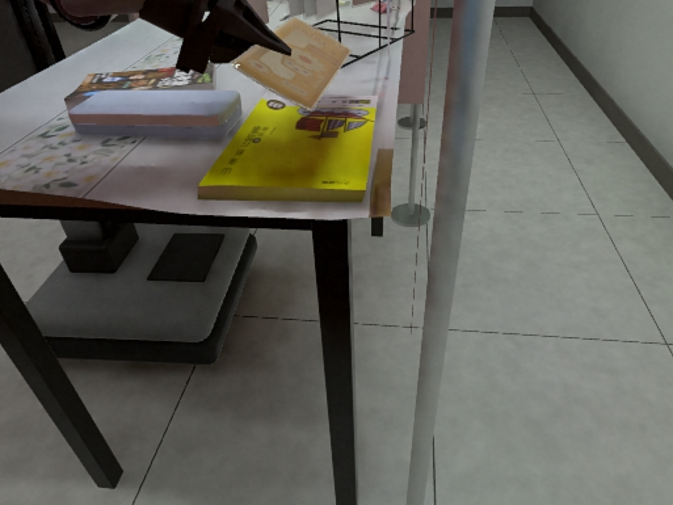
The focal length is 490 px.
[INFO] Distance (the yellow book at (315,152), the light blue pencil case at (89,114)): 0.29 m
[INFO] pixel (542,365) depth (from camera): 1.21 m
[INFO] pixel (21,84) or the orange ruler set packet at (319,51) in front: the orange ruler set packet at (319,51)
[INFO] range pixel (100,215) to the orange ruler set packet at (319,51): 0.32 m
